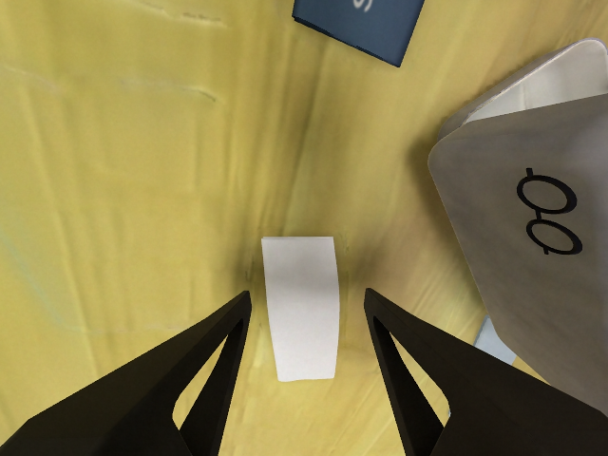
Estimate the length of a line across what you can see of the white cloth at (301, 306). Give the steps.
Physical span ≈ 5.5 cm
Opposite edges: (268, 310), (338, 303)
Apparent span = √((338 − 268)² + (310 − 303)²) = 70 px
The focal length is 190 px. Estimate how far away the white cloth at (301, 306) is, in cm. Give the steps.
Depth = focal length × physical span ÷ apparent span = 190 × 5.5 ÷ 70 = 14.9 cm
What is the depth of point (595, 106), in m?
0.04
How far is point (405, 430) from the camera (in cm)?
7.0
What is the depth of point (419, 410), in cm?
7.2
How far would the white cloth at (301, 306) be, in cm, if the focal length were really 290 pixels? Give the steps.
Depth = focal length × physical span ÷ apparent span = 290 × 5.5 ÷ 70 = 22.8 cm
